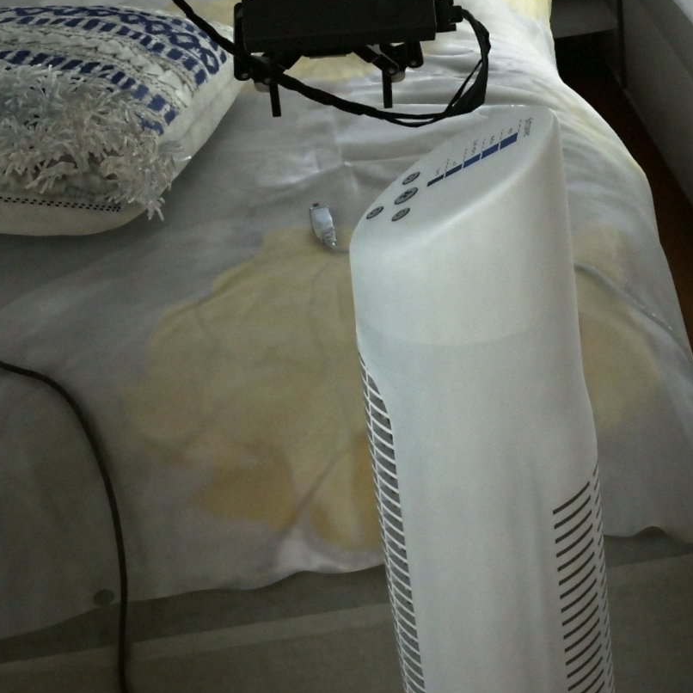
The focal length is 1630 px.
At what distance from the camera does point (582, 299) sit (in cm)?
136.7

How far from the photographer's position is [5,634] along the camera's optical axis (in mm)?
1445

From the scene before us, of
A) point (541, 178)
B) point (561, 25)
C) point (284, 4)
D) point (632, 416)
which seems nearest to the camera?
point (541, 178)

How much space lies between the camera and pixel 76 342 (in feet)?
4.619

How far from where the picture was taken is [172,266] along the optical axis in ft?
4.905

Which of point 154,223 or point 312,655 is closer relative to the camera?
point 312,655

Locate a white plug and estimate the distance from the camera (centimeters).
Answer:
(324, 233), 148.3 centimeters

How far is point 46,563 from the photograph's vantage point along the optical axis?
142.0 cm

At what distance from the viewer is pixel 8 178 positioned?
1461mm

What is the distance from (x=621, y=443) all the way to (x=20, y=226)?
1.885ft

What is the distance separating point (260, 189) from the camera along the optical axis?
159.6 cm

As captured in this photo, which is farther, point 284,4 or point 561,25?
point 561,25

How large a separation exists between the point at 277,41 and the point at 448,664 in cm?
46.1

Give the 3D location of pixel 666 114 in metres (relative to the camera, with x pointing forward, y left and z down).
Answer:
(2.961, -0.584, -0.423)

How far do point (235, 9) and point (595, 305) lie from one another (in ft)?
1.267

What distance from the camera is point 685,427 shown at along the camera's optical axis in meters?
1.379

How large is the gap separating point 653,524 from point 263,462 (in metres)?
0.341

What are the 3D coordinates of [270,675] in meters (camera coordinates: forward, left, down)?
(1.459, 0.068, 0.294)
